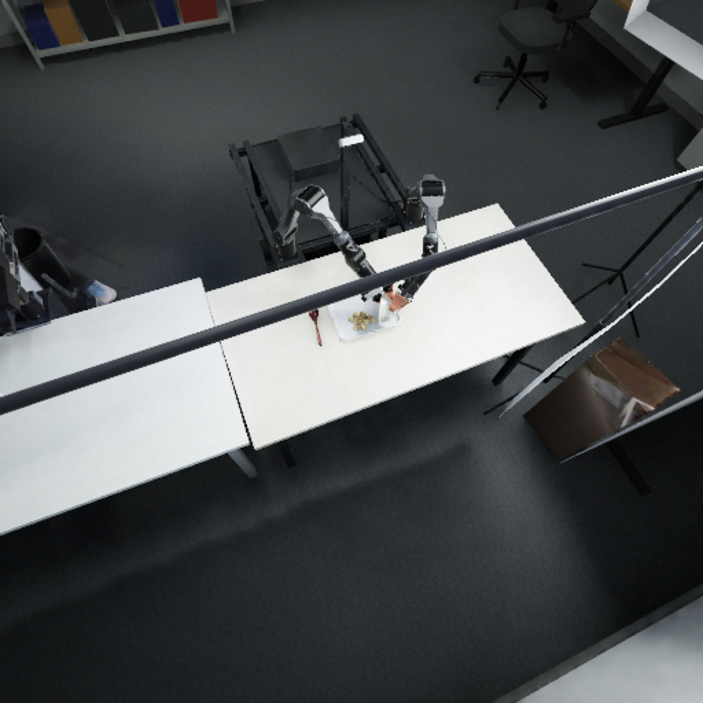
Query: What's the actual width of the box at <313, 154> (metres)? Digits only.
Result: 0.25
Query: What is the width of the carton (metres)? Digits only.
Result: 0.28
